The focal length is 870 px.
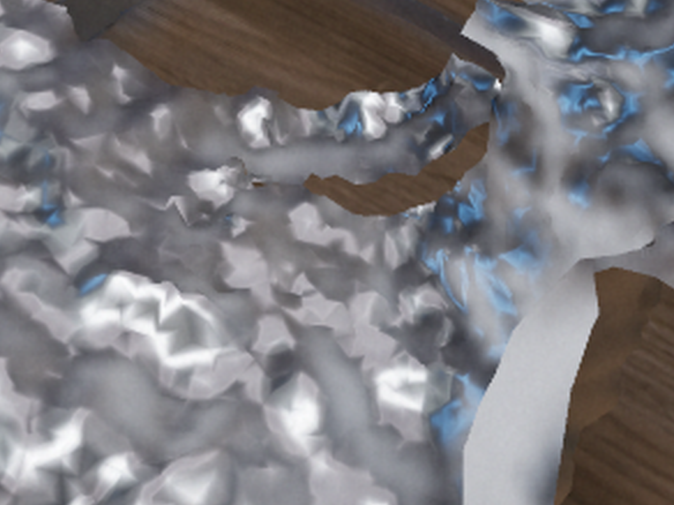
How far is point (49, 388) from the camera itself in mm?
128

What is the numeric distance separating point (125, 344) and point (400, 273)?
0.188ft

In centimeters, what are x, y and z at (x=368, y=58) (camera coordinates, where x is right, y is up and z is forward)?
(1.2, 7.8, 34.2)

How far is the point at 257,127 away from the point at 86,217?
0.06 m

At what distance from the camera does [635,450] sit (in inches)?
10.46

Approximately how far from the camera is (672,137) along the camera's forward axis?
0.413ft

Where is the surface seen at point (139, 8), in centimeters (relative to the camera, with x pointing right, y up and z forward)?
(-7.1, 8.8, 30.6)

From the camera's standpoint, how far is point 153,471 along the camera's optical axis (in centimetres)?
12.4

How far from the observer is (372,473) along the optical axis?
0.14m

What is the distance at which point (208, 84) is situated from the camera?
0.29 meters

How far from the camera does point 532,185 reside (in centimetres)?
15.8

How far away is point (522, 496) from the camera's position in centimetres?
5.9

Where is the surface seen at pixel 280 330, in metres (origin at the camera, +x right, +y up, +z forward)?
(-0.010, -0.013, 0.150)

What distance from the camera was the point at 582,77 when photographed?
0.479 ft
